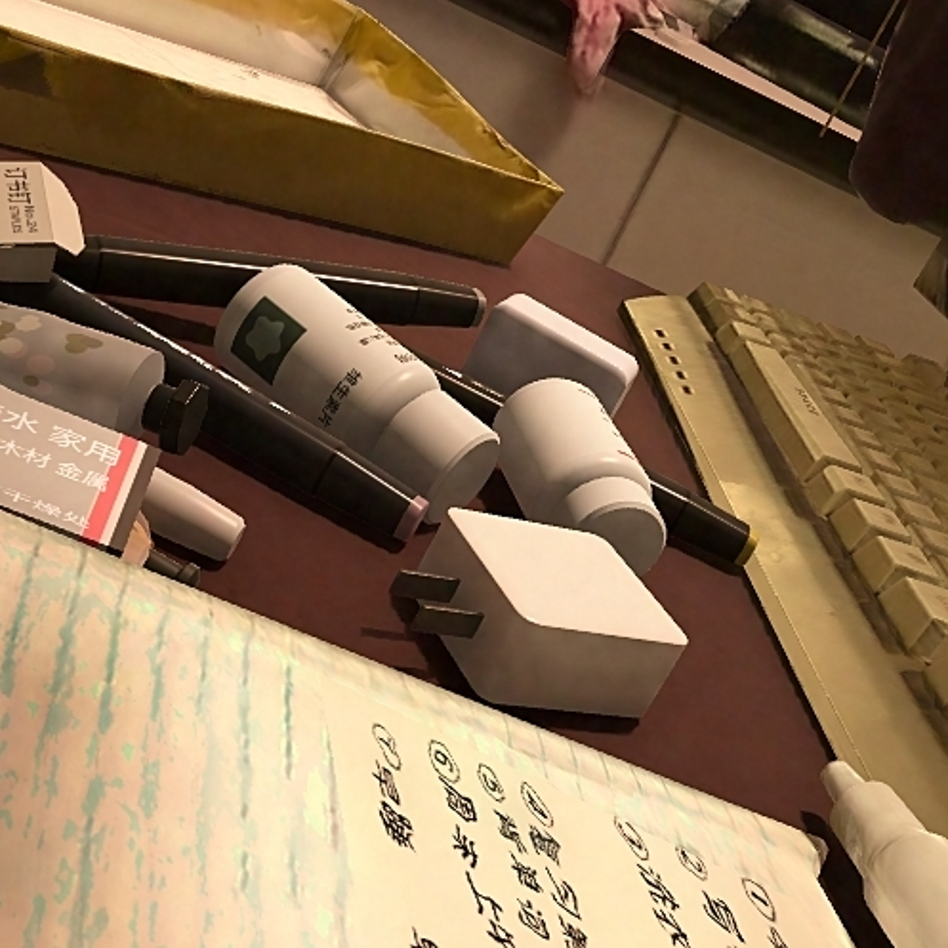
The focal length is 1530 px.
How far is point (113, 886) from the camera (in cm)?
21.2
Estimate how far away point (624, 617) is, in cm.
34.0
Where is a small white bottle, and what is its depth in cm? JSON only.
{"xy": [927, 914], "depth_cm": 29.8}
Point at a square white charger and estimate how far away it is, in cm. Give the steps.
Pixel: (573, 599)
Endpoints: (389, 589), (686, 645)
Size in pixels = sqrt((686 - 389)^2 + (645 - 589)^2) = 302 px
Real size: about 6.8 cm
Distance from the camera = focal length * real size / size in pixels = 1530 * 6.8 / 302 = 34.5 cm
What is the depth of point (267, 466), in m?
0.372
